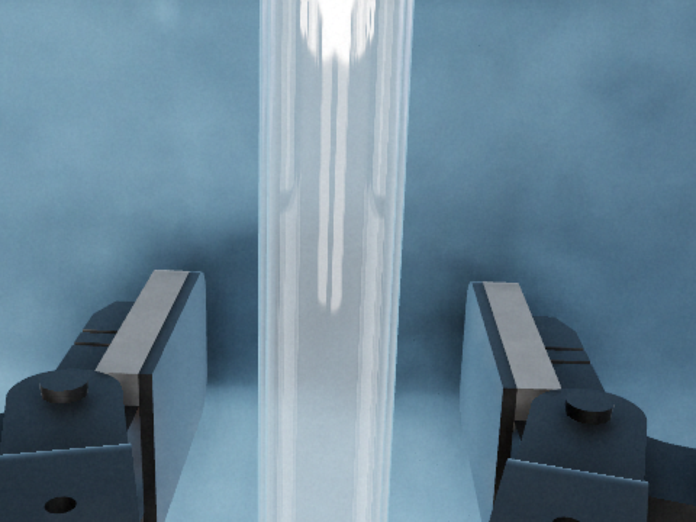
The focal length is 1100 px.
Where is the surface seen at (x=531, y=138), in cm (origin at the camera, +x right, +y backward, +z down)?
(2.6, -15.6, -1.7)

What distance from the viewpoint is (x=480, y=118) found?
0.155m

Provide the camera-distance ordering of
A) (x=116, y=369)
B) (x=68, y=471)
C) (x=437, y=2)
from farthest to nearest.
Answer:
(x=437, y=2), (x=116, y=369), (x=68, y=471)

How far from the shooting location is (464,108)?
0.506 ft

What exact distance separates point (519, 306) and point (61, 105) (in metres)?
0.070

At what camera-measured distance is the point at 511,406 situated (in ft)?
0.405

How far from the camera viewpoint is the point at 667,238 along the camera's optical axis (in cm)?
16.0

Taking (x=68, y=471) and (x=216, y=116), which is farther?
(x=216, y=116)

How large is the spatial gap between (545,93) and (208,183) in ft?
0.163

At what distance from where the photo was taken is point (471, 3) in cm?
14.9

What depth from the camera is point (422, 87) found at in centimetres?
15.3

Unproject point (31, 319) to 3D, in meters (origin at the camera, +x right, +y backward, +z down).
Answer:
(-0.048, -0.166, 0.009)

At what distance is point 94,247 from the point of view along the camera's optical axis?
16.2cm

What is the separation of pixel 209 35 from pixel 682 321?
0.081 meters

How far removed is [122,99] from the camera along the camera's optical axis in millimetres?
154

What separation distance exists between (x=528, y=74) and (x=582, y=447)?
0.205ft

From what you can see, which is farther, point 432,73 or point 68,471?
point 432,73

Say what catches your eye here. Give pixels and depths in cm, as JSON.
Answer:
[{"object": "glass tube", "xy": [318, 222], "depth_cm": 13.9}]
